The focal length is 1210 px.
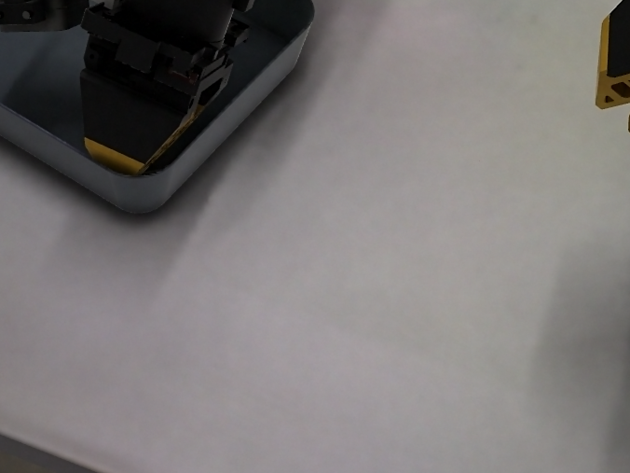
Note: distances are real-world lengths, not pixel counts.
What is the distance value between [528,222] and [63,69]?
299mm

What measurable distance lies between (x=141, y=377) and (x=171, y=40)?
176 millimetres

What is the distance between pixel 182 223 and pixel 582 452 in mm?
254

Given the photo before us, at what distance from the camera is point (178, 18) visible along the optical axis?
2.055ft

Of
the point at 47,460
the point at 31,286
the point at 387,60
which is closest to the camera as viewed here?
the point at 47,460

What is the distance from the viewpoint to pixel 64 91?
741 millimetres

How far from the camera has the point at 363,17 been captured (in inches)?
31.58

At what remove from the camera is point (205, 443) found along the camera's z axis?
616 millimetres

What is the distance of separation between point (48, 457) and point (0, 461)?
828 millimetres

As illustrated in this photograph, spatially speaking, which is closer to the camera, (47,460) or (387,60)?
(47,460)

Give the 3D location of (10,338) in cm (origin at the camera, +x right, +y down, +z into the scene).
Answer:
(-16.0, 5.3, 64.2)

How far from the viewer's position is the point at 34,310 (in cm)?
65.3

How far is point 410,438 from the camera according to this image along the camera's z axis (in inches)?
24.66

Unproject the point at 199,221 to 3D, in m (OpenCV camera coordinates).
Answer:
(-0.066, -0.009, 0.695)

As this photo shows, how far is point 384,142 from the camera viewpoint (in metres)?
0.74

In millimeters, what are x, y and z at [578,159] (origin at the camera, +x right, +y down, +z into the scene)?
(162, -47, 745)

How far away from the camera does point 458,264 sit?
2.272ft

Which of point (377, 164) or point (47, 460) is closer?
point (47, 460)

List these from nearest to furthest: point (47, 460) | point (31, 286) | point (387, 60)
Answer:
point (47, 460), point (31, 286), point (387, 60)

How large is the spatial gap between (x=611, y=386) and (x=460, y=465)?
0.10 m

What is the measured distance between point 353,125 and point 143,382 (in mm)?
215

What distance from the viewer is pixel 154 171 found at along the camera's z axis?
2.313ft

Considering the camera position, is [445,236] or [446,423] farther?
[445,236]
